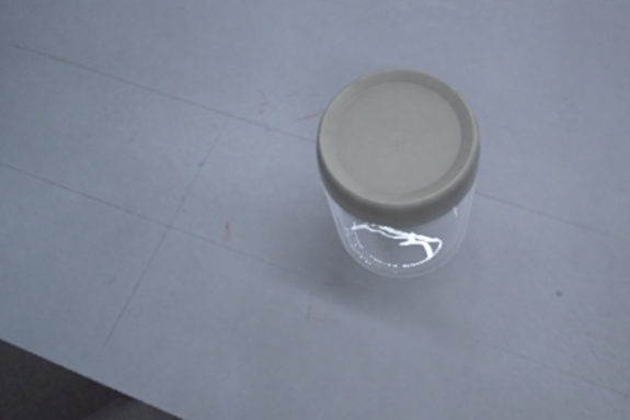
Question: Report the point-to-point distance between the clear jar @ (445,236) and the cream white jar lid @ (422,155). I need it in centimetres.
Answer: Approx. 5.6 cm.

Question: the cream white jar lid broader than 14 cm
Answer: No.

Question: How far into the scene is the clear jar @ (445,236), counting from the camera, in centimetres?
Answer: Approx. 34.0 cm.

